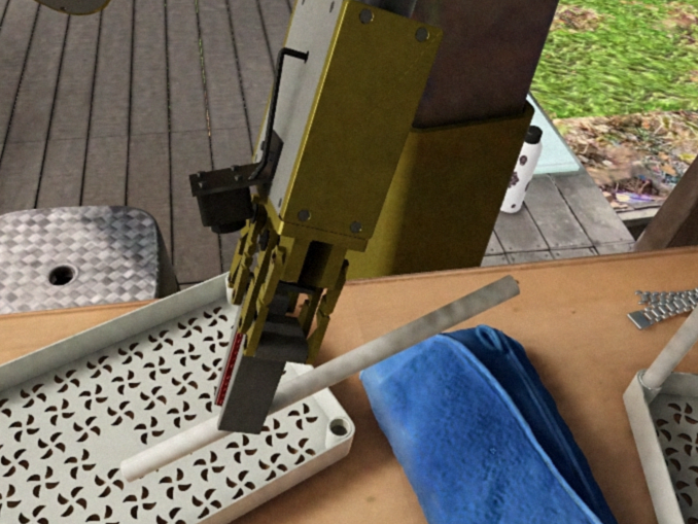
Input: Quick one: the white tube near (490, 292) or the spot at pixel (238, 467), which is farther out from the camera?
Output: The spot at pixel (238, 467).
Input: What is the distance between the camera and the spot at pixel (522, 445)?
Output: 412 millimeters.
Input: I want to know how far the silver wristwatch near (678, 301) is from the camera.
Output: 562 millimeters.
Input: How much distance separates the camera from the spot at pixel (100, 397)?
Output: 449 millimeters.
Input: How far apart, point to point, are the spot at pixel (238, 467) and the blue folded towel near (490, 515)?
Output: 161 millimeters.
